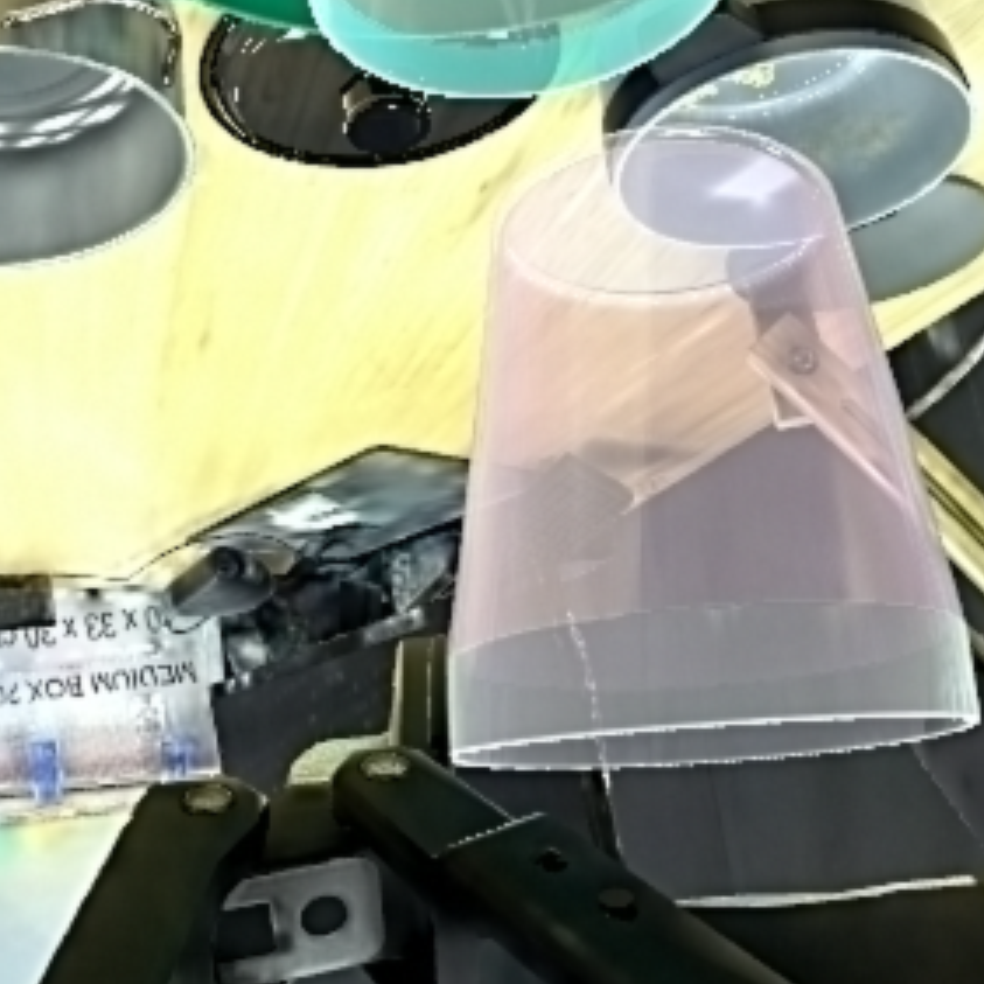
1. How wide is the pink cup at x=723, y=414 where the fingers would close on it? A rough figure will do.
about 6 centimetres
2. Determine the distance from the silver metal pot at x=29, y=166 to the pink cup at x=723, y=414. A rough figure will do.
about 31 centimetres
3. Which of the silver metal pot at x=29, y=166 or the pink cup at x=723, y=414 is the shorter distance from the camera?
the pink cup
